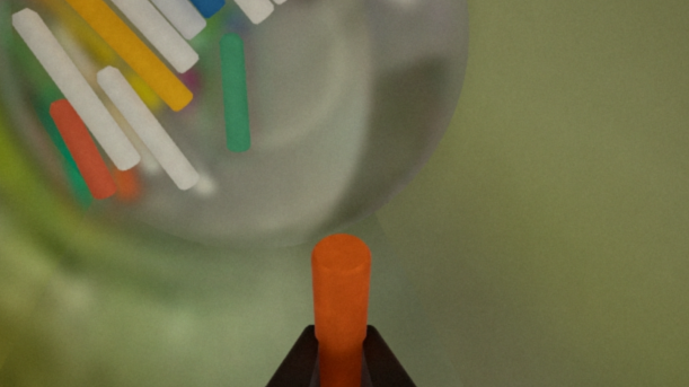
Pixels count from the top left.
### What's the z-distance of the orange chalk stick at pixel (336, 311) from the camera?
A: 6.1 centimetres
B: 14.2 centimetres
C: 9.3 centimetres
C

### Camera-to-spot at pixel (665, 108) range?
A: 22.1 centimetres
B: 11.2 centimetres
B

### farther from camera: the green chalk at pixel (233, 97) or the spot at pixel (355, 305)?
A: the green chalk at pixel (233, 97)
B: the spot at pixel (355, 305)
A

### depth check: the white chalk at pixel (180, 167) vs the spot at pixel (148, 364), which is farther
A: the white chalk at pixel (180, 167)
B: the spot at pixel (148, 364)
A

### From the camera's viewpoint, is the golden chalk at pixel (150, 64) closer in than the spot at pixel (662, 249)?
A: No
B: Yes
A

